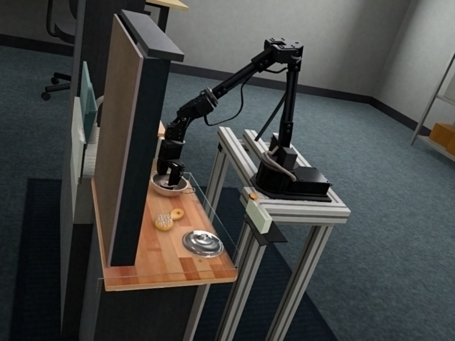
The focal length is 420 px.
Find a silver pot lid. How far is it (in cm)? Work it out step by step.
Pixel: (202, 248)
Edge pixels: (182, 238), (223, 248)
Size in pixels = √((223 - 182)² + (248 - 238)²) = 42 px
Physical size ≈ 9.2 cm
Distance from the camera = focal length · physical size / size in pixels = 420 · 9.2 / 42 = 92.0 cm
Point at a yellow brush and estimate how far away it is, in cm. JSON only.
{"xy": [168, 221], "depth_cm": 90.8}
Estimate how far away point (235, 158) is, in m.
1.266
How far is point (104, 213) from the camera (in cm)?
84.0
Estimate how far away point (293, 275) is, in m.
1.302
